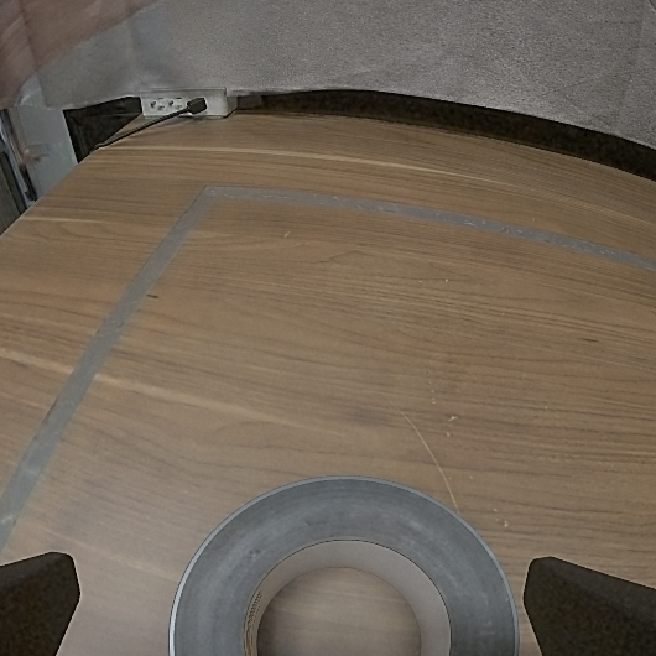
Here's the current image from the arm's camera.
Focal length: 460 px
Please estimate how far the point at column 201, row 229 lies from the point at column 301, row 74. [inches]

11.4 in

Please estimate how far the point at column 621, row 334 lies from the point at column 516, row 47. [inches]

14.6 in

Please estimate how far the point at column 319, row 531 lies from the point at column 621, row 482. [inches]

8.0 in

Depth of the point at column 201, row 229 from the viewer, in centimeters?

39.7 cm

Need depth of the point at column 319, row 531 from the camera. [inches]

6.8 in

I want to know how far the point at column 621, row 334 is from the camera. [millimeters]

325 mm

